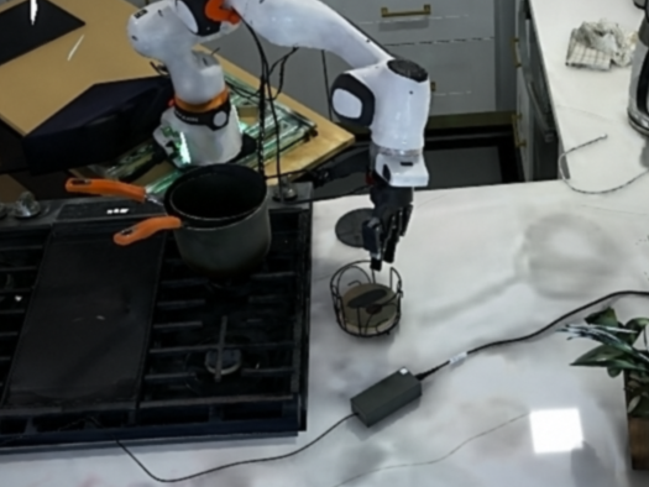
Question: Determine whether the dark pot at [209, 190] is positioned farther from the camera than the black power adapter at [385, 394].
a) Yes
b) No
Answer: a)

Question: Need the closer of the flat black panel at [9, 25] and the spot at pixel [214, 129] to the camera.
a) the spot at pixel [214, 129]
b) the flat black panel at [9, 25]
Answer: a)

Question: which is deeper the cast iron grate at [1, 335] or the spot at pixel [4, 135]
a) the cast iron grate at [1, 335]
b) the spot at pixel [4, 135]
Answer: b)

Question: Tell me how far into the scene the spot at pixel [359, 15] sits, measured from the camera.
a) 619 cm
b) 223 cm
c) 1033 cm
d) 371 cm
Answer: d)

